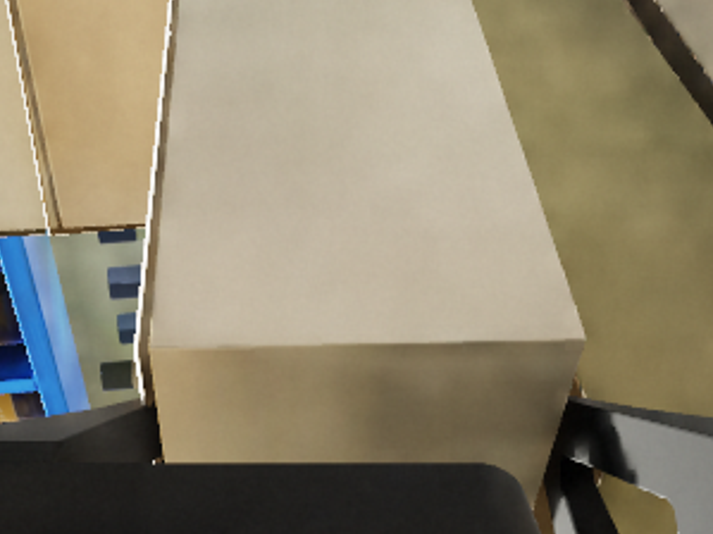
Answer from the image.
From the camera, how far is the box seen at x=449, y=318 (centimetres)? Roughly is fine.
=> The depth is 16cm.
what is distance of point x=509, y=504 to the camera
I need it in centimetres. Roughly is fine.
=> It's about 10cm away.
How far into the scene is point x=101, y=444, counting from the camera (centimetres)? Roughly is fine.
=> 13cm.
Can you tell me whether point x=118, y=518 or point x=335, y=392 is closer to the camera?
=> Point x=118, y=518 is nearer the lens.
Depth to point x=63, y=206, please. I need it in centimetres. Roughly is fine.
=> That's 43cm.
How far back from the lens is point x=320, y=206 (centimetres)? Roughly is fine.
=> It's roughly 18cm from the lens.
Checking: how far is point x=118, y=518 from the box seen at x=449, y=318 (centimetres)? Roughly is fine.
=> Straight line: 7cm.
